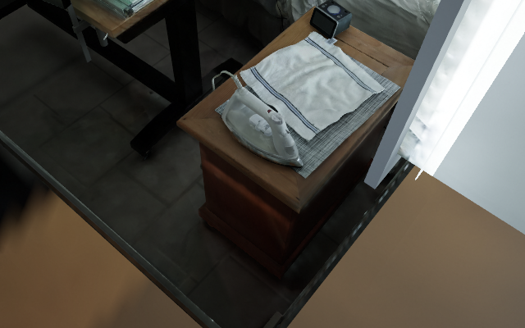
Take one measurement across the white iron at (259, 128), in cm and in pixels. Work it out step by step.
Physical size ≈ 25.4 cm
Endpoints: (228, 101), (302, 166)
Apparent size = √((302 - 228)² + (166 - 101)²) = 98 px
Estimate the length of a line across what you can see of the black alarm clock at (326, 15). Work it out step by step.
Physical size ≈ 11.7 cm
Endpoints: (315, 7), (345, 29)
Apparent size = √((345 - 315)² + (29 - 7)²) = 37 px
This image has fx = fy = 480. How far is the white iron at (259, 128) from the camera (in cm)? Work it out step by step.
Distance = focal length × physical size / apparent size = 480 × 25.4 / 98 = 124.4 cm
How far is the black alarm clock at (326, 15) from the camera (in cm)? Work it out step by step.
Distance = focal length × physical size / apparent size = 480 × 11.7 / 37 = 151.8 cm
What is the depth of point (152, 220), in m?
1.82
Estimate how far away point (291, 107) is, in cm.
134.1
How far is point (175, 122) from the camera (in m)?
1.93
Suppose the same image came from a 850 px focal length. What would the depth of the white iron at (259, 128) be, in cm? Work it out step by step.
Distance = focal length × physical size / apparent size = 850 × 25.4 / 98 = 220.3 cm
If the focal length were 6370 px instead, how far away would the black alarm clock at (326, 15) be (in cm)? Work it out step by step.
Distance = focal length × physical size / apparent size = 6370 × 11.7 / 37 = 2014.3 cm
